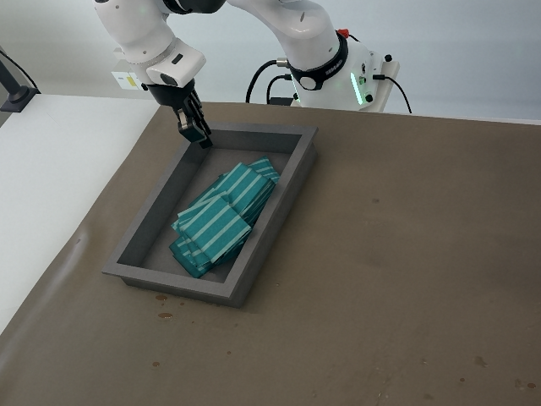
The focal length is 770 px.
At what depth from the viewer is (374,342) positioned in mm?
1128

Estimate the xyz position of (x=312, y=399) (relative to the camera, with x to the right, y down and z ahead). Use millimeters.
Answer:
(60, 281, 1104)

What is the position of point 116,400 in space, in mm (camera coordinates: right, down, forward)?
(-247, 316, 1229)

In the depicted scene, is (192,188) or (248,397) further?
(192,188)

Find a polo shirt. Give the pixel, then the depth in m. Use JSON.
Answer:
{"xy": [214, 210], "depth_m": 1.289}

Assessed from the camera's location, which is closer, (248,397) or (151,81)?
(248,397)

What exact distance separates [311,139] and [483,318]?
456mm

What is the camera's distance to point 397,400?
105.6 cm

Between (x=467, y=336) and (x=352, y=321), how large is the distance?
6.79 inches

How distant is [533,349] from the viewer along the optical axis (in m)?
1.034

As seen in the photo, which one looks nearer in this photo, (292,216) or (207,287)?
(207,287)

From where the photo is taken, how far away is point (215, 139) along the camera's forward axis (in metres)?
1.522

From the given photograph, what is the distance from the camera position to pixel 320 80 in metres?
1.566

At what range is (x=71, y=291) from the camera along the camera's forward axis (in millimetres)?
1434

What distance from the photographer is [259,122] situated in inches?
61.35

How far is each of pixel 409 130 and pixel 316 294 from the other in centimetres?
36.5

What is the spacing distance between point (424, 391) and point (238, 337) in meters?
0.314

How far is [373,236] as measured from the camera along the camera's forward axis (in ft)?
4.130

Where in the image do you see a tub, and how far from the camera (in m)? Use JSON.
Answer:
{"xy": [230, 280], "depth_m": 1.226}
